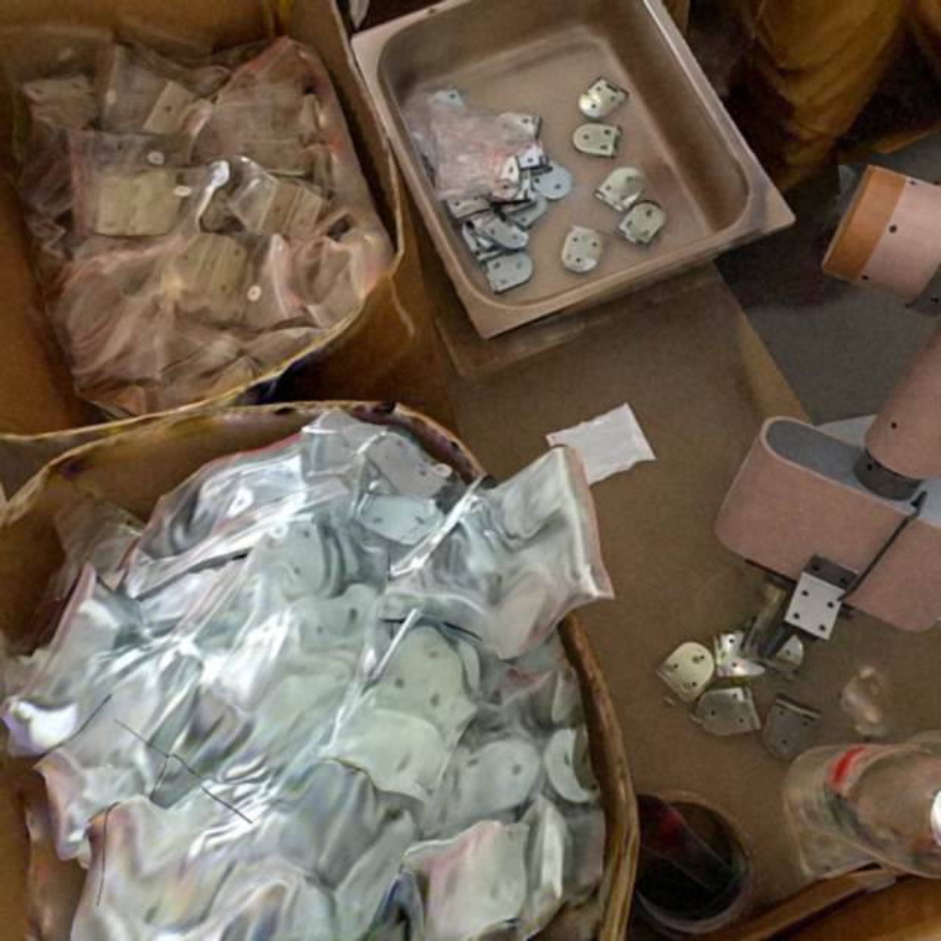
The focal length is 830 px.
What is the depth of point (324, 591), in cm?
37.6
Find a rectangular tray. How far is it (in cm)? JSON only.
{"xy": [481, 61], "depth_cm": 78.2}
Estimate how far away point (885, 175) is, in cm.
39.3
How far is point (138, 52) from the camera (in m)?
0.590
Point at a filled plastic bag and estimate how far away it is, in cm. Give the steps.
Location: (194, 854)
Edges: (105, 840), (257, 856)
Apparent size = √((257 − 105)² + (856 − 840)²) = 153 px
Physical size ≈ 6.6 cm
Distance from the camera = focal length × physical size / apparent size = 830 × 6.6 / 153 = 35.8 cm
